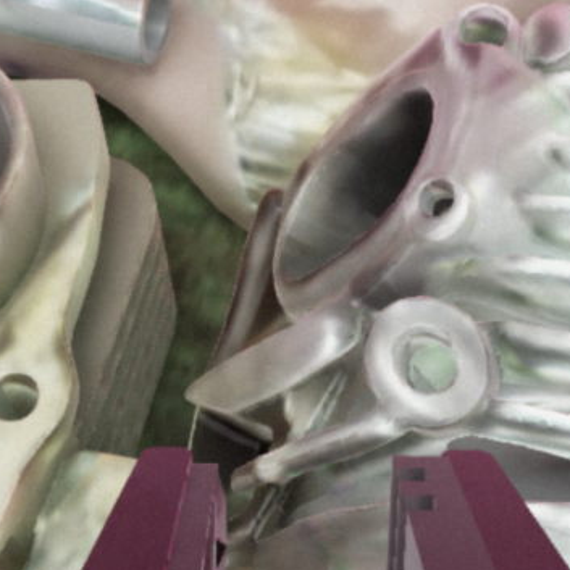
Estimate depth: pixel (272, 197). (Unit: centimetres) Write numbers in words. Eighteen centimetres.
How far is pixel (431, 247) from where the picture was taken, in centimetres? Write numbers in words. Thirteen centimetres.
I want to know how far pixel (39, 57) is from the camera. (Unit: centimetres) Write numbers in words. Twenty-seven centimetres.
Pixel (142, 414): how much farther than pixel (0, 349), in centimetres? Write numbers in words. Seven centimetres.
